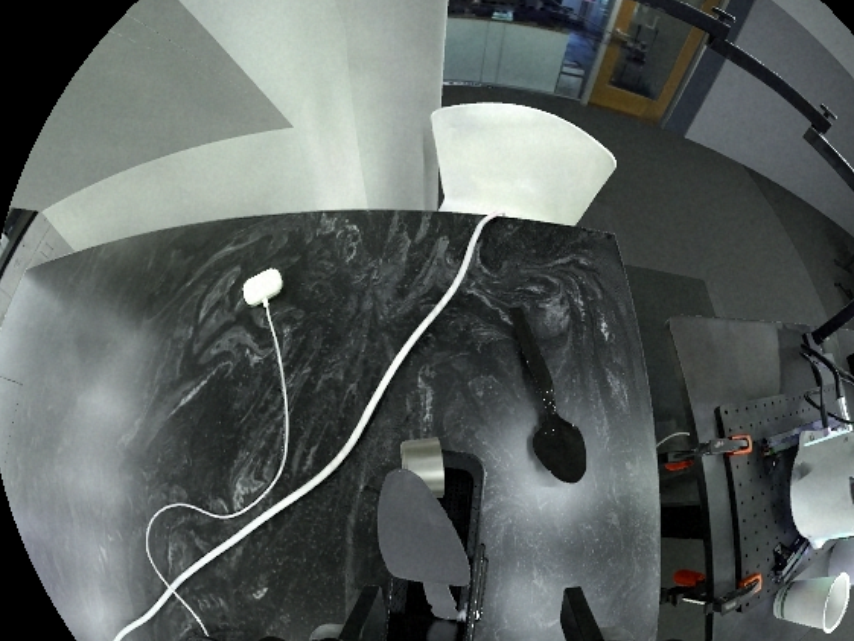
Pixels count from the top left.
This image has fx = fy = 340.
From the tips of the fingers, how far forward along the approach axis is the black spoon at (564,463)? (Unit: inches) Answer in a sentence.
In the gripper's forward direction, the gap from the tips to the black spoon at (564,463) measures 8.4in.
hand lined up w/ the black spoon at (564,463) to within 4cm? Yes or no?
no
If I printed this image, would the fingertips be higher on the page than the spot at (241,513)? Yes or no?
No.
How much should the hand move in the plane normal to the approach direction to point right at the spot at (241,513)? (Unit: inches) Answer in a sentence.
The sideways and vertical offset from the gripper's axis to the spot at (241,513) is 10.5in left and 2.8in down.
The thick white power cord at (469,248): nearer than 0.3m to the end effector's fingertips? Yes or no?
no
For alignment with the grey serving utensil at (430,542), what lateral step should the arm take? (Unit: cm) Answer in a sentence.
For the fingers to line up with the grey serving utensil at (430,542), the hand should shift 2.5cm left.
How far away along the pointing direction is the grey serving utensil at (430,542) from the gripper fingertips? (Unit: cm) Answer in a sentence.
Ignoring sideways offset, the grey serving utensil at (430,542) is ahead of the fingertips along the gripper's pointing direction by 4.4cm.
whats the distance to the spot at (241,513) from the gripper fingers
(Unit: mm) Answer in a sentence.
From the end effector fingertips to the spot at (241,513) it is 319mm.
